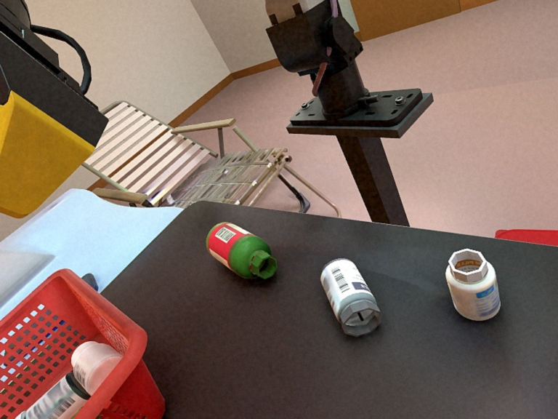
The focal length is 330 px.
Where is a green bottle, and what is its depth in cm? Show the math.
Pixel: (237, 243)
Opposite edges: (232, 270), (251, 233)
Span in pixels = √((251 − 232)² + (270 − 233)²) = 42 px
Physical span ≈ 3.9 cm
Distance from the camera = focal length × physical span ÷ span in pixels = 330 × 3.9 ÷ 42 = 30.6 cm
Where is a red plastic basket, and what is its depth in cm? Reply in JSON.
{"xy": [131, 394], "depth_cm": 22.1}
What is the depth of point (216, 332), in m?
0.298
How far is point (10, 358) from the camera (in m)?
0.458
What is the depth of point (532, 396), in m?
0.167
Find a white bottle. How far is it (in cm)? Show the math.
Pixel: (471, 302)
Opposite edges: (463, 249), (483, 320)
Span in pixels = √((483 − 463)² + (320 − 249)²) = 74 px
Physical span ≈ 4.6 cm
Distance from the camera = focal length × physical span ÷ span in pixels = 330 × 4.6 ÷ 74 = 20.5 cm
